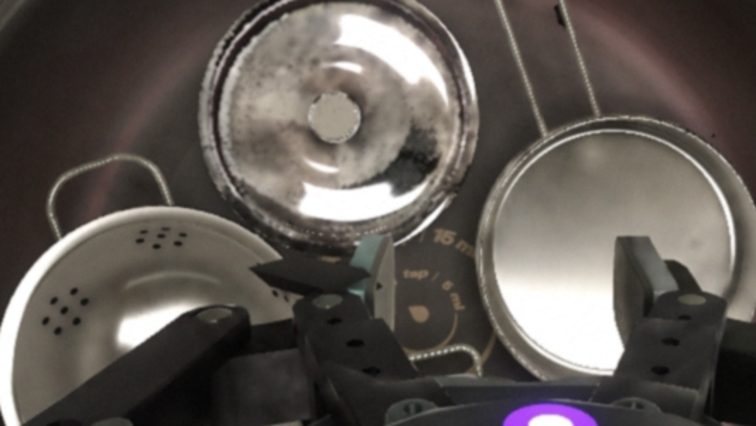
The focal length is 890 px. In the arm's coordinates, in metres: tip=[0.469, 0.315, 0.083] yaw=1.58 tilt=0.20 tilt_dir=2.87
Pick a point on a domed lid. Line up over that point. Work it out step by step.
Domed lid: at (305, 123)
Where the gripper would land: (484, 229)
Error right in the image ≈ -0.060 m
Error up in the image ≈ 0.036 m
Image right, in the arm's axes = (cos(yaw), sin(yaw)) = (cos(1.58), sin(1.58)) = (-0.009, 1.000)
Image up, in the arm's axes = (-sin(yaw), cos(yaw)) = (-1.000, -0.009)
Move = error right × image right + error up × image up = -0.060 × (-0.009, 1.000) + 0.036 × (-1.000, -0.009) = (-0.035, -0.060) m
New position = tip + move = (0.469, 0.315) + (-0.035, -0.060) = (0.434, 0.255) m
Length of the move = √((-0.035)² + (-0.060)²) = 0.069 m
Lined up before moving (within 0.02 m)? 0.069 ≥ 0.02, so no
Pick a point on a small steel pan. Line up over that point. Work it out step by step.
Small steel pan: at (547, 225)
Where the gripper would land: (484, 229)
Error right in the image ≈ 0.024 m
Error up in the image ≈ -0.001 m
Image right, in the arm's axes = (cos(yaw), sin(yaw)) = (cos(1.58), sin(1.58)) = (-0.009, 1.000)
Image up, in the arm's axes = (-sin(yaw), cos(yaw)) = (-1.000, -0.009)
Move = error right × image right + error up × image up = 0.024 × (-0.009, 1.000) + (-0.001) × (-1.000, -0.009) = (0.001, 0.024) m
New position = tip + move = (0.469, 0.315) + (0.001, 0.024) = (0.470, 0.339) m
Length of the move = √(0.001² + 0.024²) = 0.024 m
Lined up before moving (within 0.02 m)? 0.024 ≥ 0.02, so no
